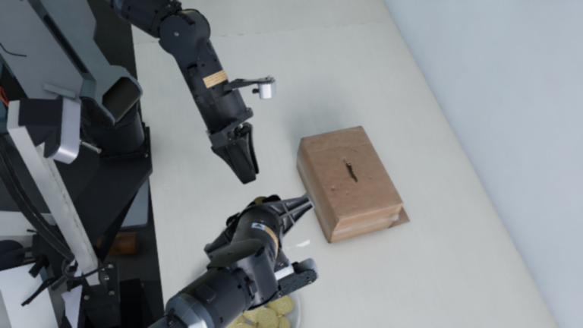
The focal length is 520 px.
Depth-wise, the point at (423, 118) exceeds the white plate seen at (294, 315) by 0.32 m.
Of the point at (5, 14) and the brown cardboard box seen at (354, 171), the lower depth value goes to the brown cardboard box seen at (354, 171).
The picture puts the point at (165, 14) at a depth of 0.71 m.
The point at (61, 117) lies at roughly 0.55 m from the camera.
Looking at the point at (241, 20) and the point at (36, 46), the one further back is the point at (36, 46).
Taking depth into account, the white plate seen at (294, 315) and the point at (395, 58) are 0.74 m apart.
